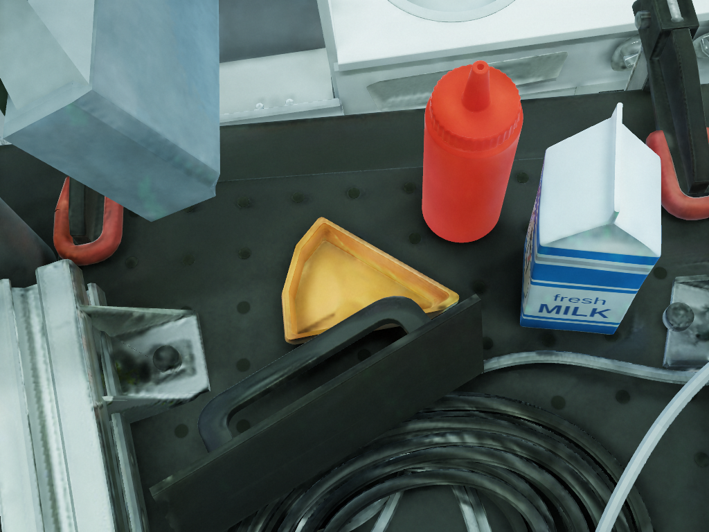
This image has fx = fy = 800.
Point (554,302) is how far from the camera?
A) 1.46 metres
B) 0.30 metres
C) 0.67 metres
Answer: B)
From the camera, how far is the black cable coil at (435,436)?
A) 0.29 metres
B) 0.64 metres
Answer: A)
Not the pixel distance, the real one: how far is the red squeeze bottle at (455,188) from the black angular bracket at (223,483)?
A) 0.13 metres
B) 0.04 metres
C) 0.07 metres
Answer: A)
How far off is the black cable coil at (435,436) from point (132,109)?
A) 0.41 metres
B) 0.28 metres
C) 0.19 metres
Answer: C)
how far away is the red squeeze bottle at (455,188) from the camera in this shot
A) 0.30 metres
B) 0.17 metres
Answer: A)
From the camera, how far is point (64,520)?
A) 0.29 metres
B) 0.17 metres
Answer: A)
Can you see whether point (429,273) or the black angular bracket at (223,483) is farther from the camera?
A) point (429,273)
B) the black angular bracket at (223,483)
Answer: A)
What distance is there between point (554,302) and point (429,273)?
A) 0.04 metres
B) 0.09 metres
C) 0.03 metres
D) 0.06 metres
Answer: D)
